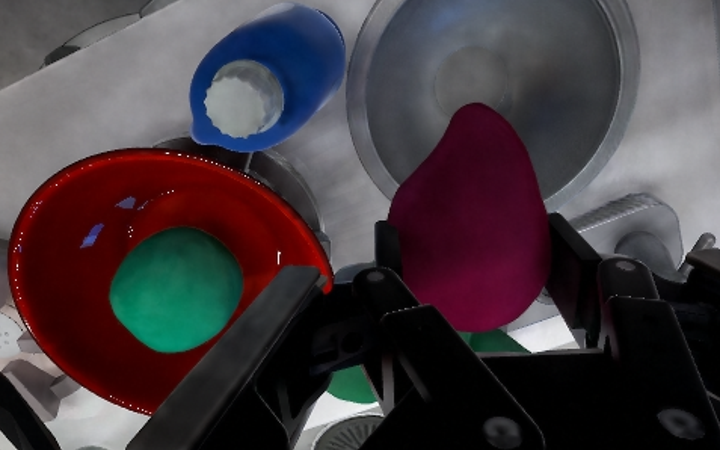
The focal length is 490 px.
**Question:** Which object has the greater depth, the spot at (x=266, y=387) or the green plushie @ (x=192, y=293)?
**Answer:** The green plushie @ (x=192, y=293)

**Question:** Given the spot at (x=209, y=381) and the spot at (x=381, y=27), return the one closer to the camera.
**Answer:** The spot at (x=209, y=381)

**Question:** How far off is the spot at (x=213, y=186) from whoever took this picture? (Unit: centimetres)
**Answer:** 27.0 centimeters

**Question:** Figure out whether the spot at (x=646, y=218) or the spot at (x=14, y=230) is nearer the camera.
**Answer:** The spot at (x=14, y=230)

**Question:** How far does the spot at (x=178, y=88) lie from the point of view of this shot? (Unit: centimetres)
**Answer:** 27.9 centimeters

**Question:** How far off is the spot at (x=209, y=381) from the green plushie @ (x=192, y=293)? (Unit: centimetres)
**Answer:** 16.6 centimeters

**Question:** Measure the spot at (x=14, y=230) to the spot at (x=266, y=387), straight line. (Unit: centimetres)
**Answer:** 19.5 centimeters

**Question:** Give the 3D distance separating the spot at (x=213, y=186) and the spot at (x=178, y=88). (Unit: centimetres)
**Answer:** 6.0 centimeters

